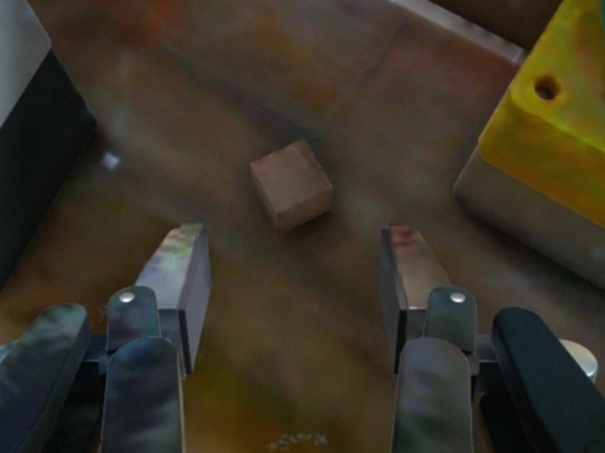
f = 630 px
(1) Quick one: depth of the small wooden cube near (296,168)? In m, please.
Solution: roughly 0.195 metres
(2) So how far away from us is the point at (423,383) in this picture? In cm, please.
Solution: roughly 8.8 centimetres
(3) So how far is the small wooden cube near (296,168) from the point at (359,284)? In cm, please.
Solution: roughly 4.3 centimetres
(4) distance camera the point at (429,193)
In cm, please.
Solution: roughly 21.4 centimetres
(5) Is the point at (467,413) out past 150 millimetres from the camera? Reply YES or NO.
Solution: NO
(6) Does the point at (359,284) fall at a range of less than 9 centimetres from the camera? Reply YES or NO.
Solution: NO
